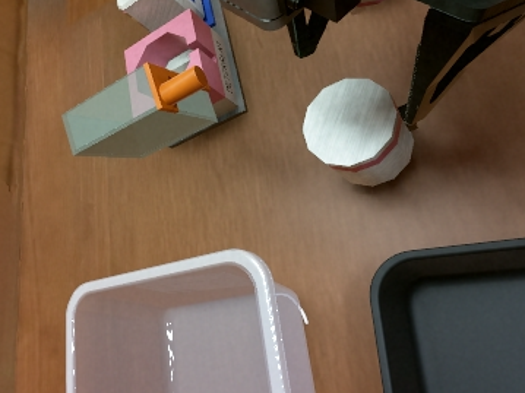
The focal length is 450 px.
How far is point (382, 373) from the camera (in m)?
0.278
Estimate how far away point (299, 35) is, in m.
0.287
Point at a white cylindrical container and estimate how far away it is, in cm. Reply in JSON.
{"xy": [356, 140], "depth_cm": 28.9}
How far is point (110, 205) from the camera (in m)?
0.515
